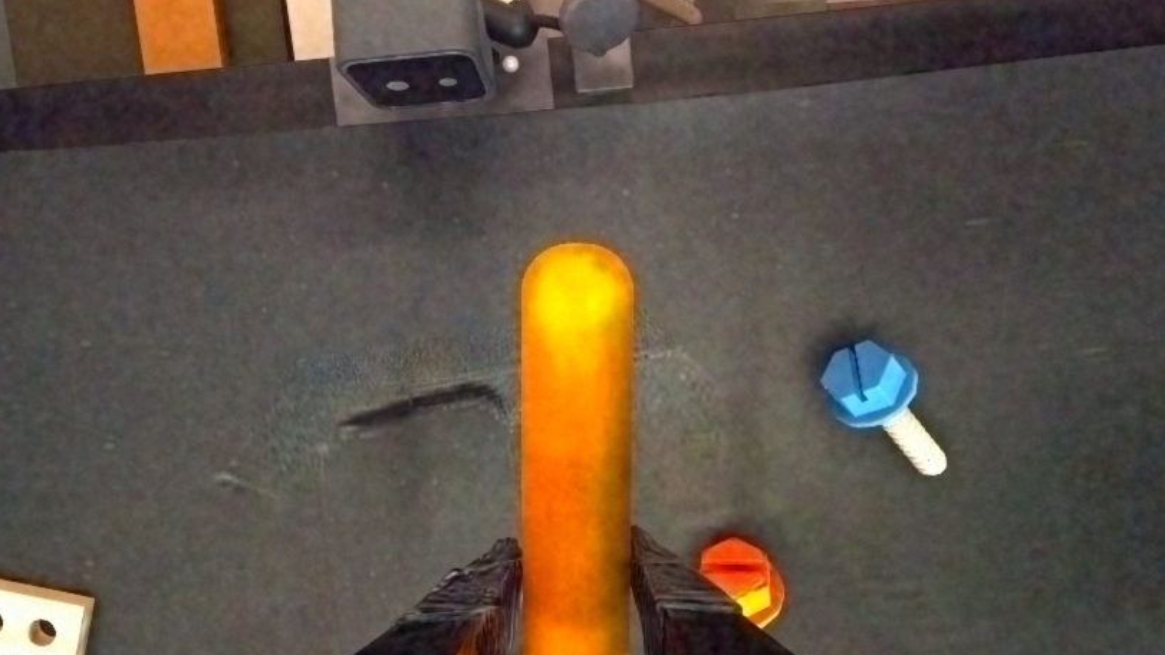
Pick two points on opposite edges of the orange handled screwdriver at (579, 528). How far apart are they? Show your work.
Real size ≈ 1.8 cm
Edges: (522, 528), (630, 528)
Size in pixels = 630 - 522 = 108 px
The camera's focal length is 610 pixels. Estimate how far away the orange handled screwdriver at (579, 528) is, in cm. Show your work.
Distance from the camera = focal length * real size / size in pixels = 610 * 1.8 / 108 = 10.2 cm
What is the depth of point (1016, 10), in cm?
23.8
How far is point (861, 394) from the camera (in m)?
0.221
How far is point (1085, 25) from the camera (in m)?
0.239
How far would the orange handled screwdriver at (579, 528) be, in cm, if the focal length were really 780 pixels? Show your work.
Distance from the camera = focal length * real size / size in pixels = 780 * 1.8 / 108 = 13.0 cm
